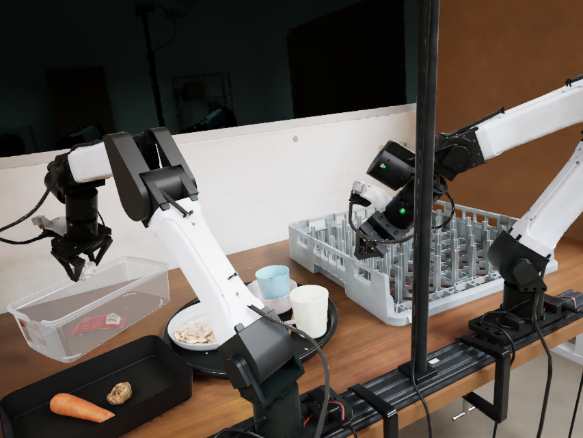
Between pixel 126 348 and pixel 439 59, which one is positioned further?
pixel 439 59

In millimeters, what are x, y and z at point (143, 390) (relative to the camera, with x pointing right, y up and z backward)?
(-253, -292, -697)

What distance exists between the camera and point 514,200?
1335mm

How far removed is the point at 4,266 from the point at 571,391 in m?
1.991

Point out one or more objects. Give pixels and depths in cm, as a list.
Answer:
- clear plastic bin [122, 282]: 108.0 cm
- white cup [315, 297]: 84.2 cm
- long orange scrap [69, 403]: 63.9 cm

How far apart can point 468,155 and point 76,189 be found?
2.198 feet

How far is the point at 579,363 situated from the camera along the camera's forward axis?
1814 millimetres

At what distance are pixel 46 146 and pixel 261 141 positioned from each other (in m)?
0.594

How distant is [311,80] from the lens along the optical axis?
1.383 metres

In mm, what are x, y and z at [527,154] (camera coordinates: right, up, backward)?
(695, 190, -1263)

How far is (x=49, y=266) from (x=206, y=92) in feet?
2.139

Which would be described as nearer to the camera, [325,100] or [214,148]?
[214,148]

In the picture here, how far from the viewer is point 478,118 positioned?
1.389 metres

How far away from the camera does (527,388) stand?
1.696m

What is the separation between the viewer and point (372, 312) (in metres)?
0.885

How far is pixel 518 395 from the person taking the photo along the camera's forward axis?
1.663 metres

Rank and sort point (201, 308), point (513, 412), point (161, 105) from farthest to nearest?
point (513, 412) > point (161, 105) > point (201, 308)

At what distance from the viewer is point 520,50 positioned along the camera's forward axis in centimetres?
121.7
